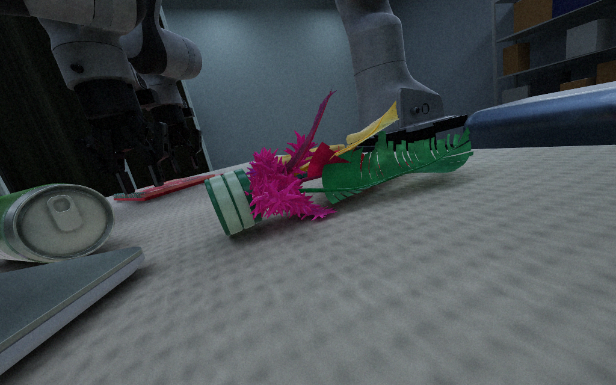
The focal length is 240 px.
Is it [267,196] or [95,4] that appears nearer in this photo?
[267,196]

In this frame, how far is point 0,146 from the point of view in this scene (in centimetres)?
70.8

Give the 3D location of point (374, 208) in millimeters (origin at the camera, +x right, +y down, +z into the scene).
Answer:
(41, 10, 148)

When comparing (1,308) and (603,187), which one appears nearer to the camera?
(1,308)

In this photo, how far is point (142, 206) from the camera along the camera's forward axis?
0.382 meters

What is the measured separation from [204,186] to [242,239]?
0.346 m

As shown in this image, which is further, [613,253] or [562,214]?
[562,214]

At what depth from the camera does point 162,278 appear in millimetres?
119

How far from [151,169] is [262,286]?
0.401 m

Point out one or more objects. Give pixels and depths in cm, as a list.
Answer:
- colorful decorative toy (338, 176): 16.0 cm
- gray laptop (38, 298): 9.1 cm

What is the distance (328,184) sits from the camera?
6.22 inches

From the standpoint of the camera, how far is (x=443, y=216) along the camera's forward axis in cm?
11.7

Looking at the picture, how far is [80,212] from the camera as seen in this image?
6.79 inches

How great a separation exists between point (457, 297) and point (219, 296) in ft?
0.268

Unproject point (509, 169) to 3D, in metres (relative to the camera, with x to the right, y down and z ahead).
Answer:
(0.138, -0.015, 0.164)

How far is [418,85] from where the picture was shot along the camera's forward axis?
0.506 m

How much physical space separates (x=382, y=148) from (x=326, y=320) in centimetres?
14.0

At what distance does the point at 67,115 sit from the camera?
1004 millimetres
